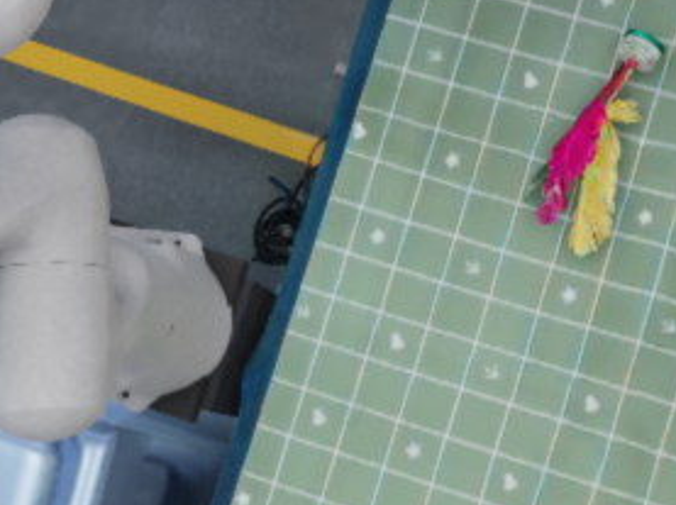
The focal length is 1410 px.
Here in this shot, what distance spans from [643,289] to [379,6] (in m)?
0.40

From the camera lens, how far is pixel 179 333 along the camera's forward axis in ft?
4.29

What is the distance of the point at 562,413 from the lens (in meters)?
1.36

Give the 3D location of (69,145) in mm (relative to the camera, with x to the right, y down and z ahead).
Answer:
(-207, -83, 1087)

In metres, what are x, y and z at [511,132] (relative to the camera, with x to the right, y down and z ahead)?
(0.173, -0.120, 1.417)

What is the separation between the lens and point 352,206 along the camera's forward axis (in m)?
1.43

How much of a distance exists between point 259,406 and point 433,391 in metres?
0.17

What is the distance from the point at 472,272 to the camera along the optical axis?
1402 millimetres

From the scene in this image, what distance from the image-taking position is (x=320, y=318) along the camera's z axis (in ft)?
4.66

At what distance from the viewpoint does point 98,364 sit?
3.508 feet

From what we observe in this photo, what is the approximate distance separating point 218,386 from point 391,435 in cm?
18.3

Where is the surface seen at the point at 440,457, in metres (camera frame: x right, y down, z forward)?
(0.099, 0.199, 1.378)

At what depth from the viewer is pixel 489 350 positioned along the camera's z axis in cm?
138.7

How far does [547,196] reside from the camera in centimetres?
136.2

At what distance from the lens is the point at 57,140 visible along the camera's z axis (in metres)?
1.08

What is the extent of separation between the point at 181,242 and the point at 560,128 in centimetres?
39.7

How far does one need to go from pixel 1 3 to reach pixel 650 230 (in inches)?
31.39
